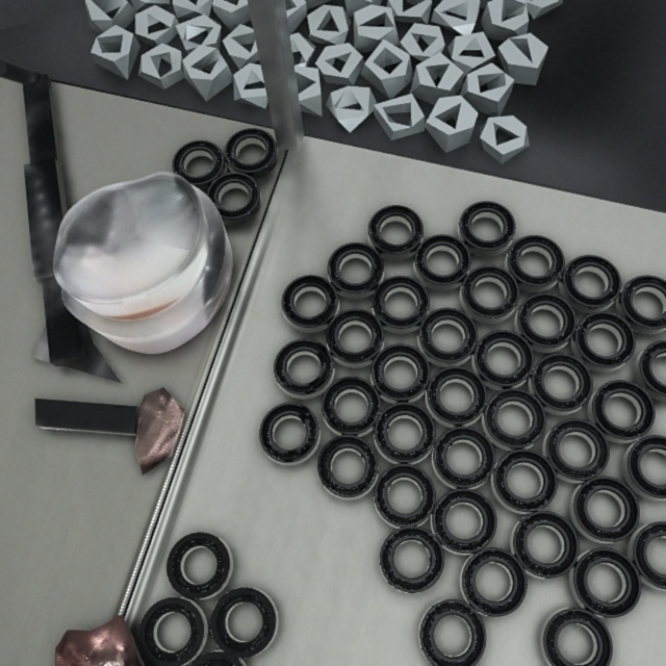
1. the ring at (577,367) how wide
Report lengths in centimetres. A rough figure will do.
7
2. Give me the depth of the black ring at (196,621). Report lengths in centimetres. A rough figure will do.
83
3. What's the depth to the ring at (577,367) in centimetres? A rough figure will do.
90
